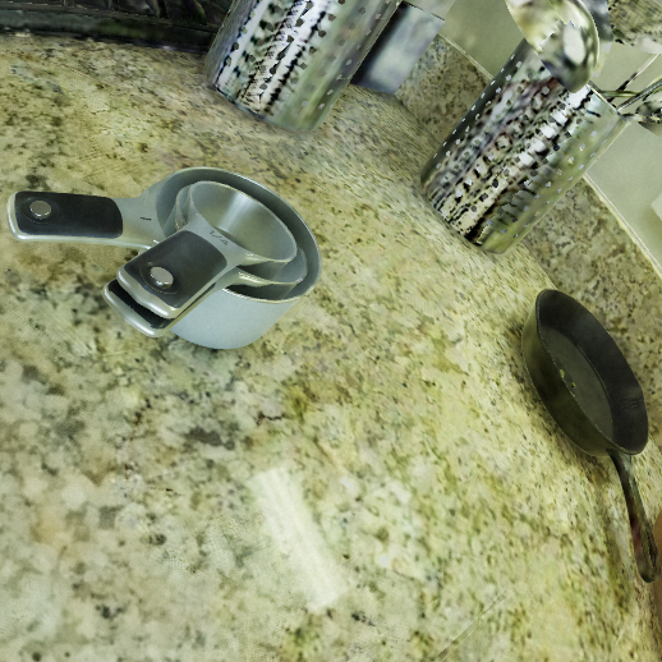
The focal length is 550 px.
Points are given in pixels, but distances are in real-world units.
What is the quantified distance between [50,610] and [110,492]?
2.04 inches

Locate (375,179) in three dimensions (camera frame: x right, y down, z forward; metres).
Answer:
(0.041, -0.129, 0.465)

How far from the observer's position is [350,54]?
1.282 ft

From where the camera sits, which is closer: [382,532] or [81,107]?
[382,532]

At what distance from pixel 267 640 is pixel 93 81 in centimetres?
36.4

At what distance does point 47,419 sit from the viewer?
7.50 inches

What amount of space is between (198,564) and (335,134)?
39.5 centimetres

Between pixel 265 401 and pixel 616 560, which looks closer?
pixel 265 401

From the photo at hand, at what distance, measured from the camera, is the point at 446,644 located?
9.21 inches

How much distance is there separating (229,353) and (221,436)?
1.81 inches

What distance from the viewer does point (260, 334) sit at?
263 mm

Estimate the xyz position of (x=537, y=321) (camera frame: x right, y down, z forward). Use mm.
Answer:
(159, -6, 403)

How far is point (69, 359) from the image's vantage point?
0.691ft

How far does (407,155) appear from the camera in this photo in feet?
1.781

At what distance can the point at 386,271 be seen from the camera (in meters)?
0.384

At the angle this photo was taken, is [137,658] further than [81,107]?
No

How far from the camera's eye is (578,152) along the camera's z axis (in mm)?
416
